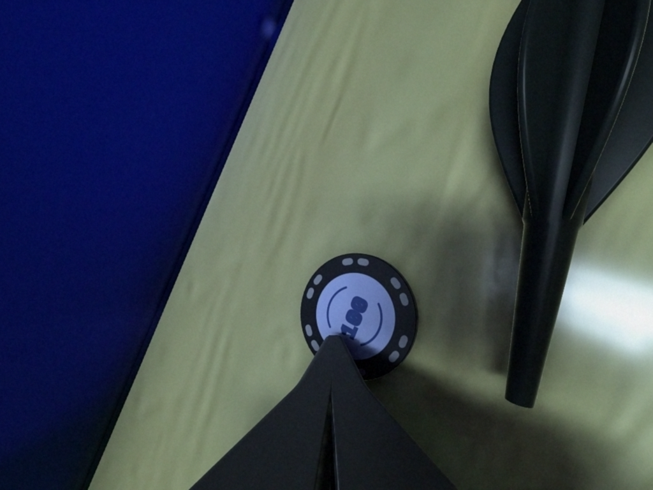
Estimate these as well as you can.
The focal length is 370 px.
camera range to the spot at (429, 453):
0.11 m
direct distance the spot at (506, 439)–the spot at (330, 385):
0.05 m
depth at the spot at (506, 439):
0.10 m
greater camera distance (the spot at (652, 226), the spot at (475, 129)):
the spot at (475, 129)
